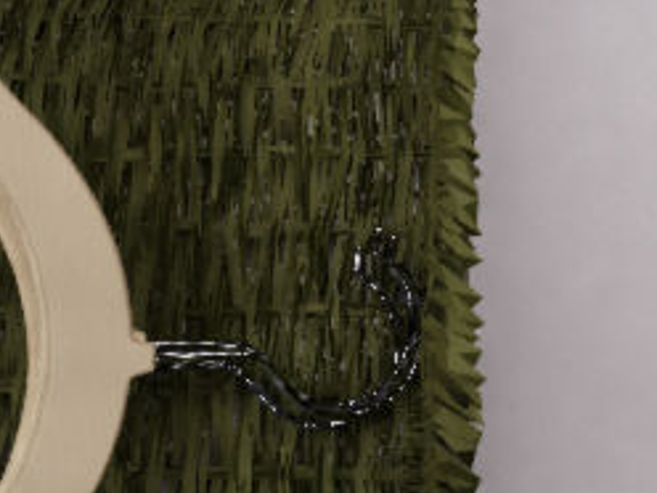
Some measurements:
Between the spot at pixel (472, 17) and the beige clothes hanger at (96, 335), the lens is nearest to the spot at pixel (472, 17).
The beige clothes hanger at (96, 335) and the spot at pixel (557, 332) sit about 13.5 cm from each other.
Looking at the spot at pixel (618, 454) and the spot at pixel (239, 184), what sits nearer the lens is the spot at pixel (618, 454).
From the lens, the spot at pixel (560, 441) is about 21.2 cm away.
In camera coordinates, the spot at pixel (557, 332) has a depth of 22.2 cm.
